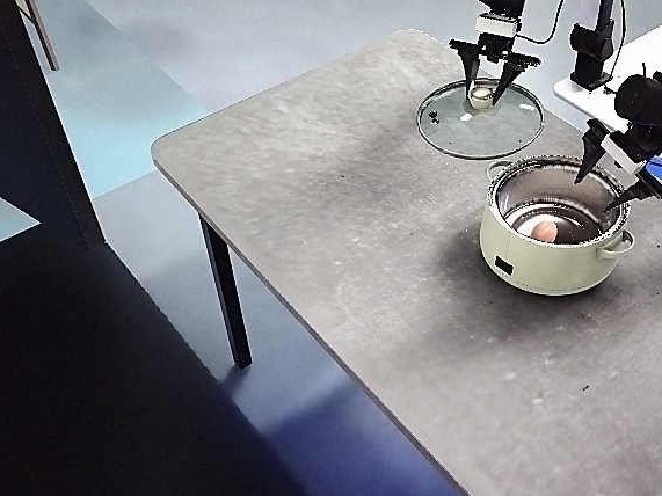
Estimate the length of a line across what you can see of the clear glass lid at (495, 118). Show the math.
True size ≈ 23.7 cm
Edges: (416, 118), (546, 118)
Size in the image = 546 - 416 = 130 px
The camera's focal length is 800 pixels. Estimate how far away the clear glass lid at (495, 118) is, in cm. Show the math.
Distance from the camera = focal length * true size / size in the image = 800 * 23.7 / 130 = 145.8 cm
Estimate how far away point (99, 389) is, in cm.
227.8
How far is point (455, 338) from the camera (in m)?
1.36
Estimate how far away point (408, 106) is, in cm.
178.8
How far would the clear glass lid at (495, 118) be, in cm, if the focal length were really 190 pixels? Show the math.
Distance from the camera = focal length * true size / size in the image = 190 * 23.7 / 130 = 34.6 cm
